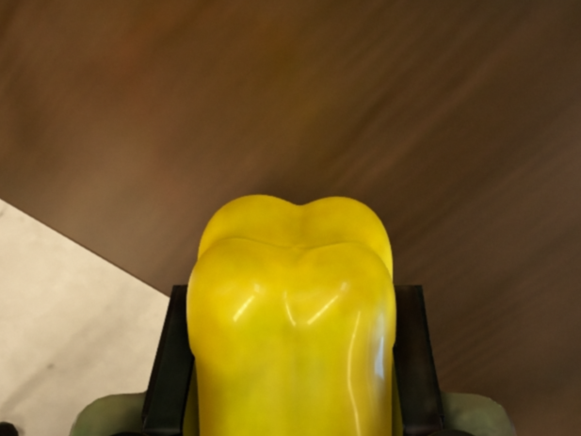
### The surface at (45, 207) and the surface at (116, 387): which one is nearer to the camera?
the surface at (45, 207)

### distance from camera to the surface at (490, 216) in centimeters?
19.9 centimetres

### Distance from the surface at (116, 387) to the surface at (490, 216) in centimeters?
120.9 centimetres

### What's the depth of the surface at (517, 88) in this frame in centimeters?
17.6 centimetres

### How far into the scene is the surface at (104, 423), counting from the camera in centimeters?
12.3 centimetres

